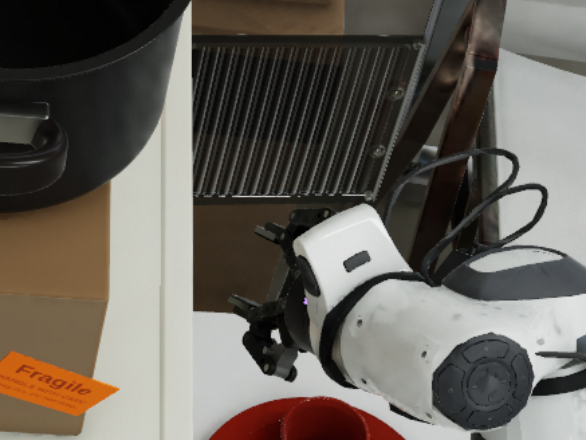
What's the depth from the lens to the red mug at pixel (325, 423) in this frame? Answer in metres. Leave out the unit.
2.58
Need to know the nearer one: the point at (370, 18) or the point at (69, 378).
point at (69, 378)
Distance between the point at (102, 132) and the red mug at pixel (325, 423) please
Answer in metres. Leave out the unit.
1.14
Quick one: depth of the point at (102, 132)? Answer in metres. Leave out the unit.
1.48
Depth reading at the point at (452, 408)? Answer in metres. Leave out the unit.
1.67
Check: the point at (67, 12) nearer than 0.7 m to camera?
No.
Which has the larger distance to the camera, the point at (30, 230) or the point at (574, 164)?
point at (574, 164)
